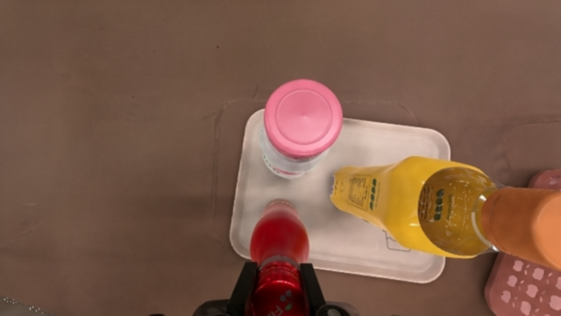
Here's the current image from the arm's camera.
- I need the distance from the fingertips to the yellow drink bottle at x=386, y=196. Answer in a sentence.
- Distance from the claw tips to the yellow drink bottle at x=386, y=196 is estimated at 9.1cm.
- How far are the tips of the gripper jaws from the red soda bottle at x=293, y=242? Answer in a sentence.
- The gap from the gripper tips to the red soda bottle at x=293, y=242 is around 2.6cm.
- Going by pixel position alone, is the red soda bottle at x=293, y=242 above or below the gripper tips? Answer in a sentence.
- In the shot, the red soda bottle at x=293, y=242 is above the gripper tips.
